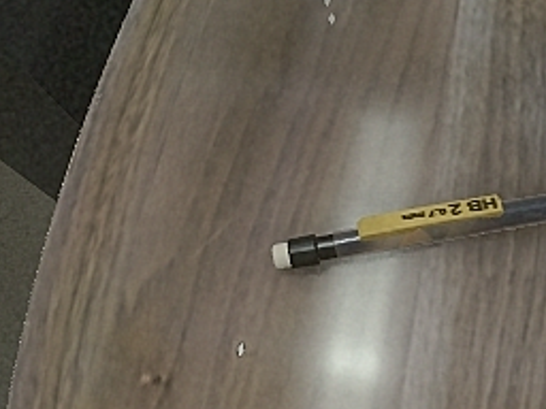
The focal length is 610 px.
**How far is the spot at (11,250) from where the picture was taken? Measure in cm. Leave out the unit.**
120.3

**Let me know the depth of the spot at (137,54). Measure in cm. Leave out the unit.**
19.0

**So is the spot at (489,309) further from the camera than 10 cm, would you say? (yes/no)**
Yes

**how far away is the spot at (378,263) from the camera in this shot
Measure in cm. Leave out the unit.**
14.9

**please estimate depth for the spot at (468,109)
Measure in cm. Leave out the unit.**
16.0

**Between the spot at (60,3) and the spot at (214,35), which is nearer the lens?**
spot at (214,35)

